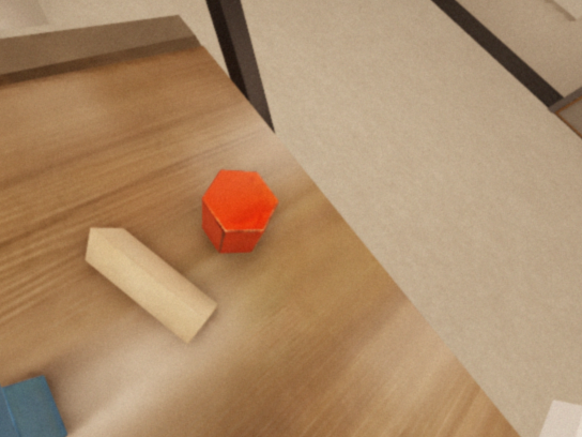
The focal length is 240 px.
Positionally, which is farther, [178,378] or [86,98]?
[86,98]

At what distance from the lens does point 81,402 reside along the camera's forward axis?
100mm

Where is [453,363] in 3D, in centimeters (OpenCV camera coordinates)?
(11.2, 10.4, 18.0)

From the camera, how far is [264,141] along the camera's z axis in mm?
206

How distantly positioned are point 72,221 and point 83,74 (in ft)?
0.400

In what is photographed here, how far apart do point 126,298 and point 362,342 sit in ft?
0.489

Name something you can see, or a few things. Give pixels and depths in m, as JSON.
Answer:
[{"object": "plain wooden triangular prism", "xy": [154, 292], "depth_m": 0.117}, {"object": "red hexagonal block", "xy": [228, 223], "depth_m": 0.121}]

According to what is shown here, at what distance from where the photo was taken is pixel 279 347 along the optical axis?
143 millimetres

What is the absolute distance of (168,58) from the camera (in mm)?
208

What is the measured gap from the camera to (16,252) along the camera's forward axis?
4.48 inches

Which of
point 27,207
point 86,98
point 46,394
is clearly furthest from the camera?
point 86,98

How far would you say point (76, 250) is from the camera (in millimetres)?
124

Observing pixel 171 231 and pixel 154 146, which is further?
pixel 154 146

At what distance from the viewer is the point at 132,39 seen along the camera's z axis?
7.95 inches

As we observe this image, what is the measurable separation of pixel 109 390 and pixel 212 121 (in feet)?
0.618

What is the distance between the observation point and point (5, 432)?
2.68 inches

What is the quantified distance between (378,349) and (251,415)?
0.090 metres

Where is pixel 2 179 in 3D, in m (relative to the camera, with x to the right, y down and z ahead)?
(-0.172, -0.023, 0.125)
